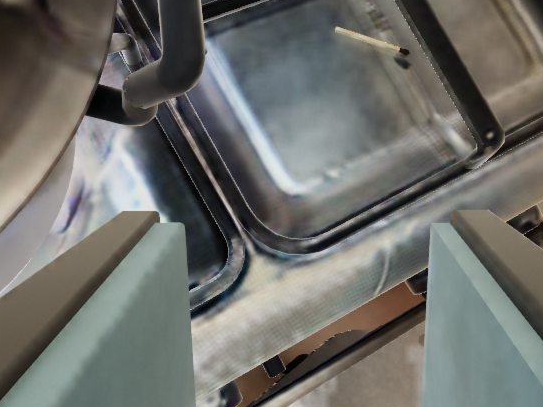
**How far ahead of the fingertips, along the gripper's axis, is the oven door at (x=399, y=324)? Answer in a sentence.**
The oven door at (x=399, y=324) lies ahead of the gripper tips, along the gripper axis, by 34 cm.

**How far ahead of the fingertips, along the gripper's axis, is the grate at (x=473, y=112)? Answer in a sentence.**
The grate at (x=473, y=112) lies ahead of the gripper tips, along the gripper axis, by 22 cm.

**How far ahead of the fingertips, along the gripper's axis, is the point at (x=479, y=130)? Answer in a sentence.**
The point at (x=479, y=130) lies ahead of the gripper tips, along the gripper axis, by 22 cm.

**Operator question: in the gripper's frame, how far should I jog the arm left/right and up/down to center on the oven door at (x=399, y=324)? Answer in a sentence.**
Aligning the claw with the oven door at (x=399, y=324) in the gripper's frame takes 6 cm right and 16 cm down.

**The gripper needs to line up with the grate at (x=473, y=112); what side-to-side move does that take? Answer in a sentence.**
Compared with the fingertips, the grate at (x=473, y=112) sits off to the side by 7 cm right.

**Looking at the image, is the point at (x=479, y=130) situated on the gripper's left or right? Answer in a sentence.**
Relative to the gripper, the point at (x=479, y=130) is on the right.

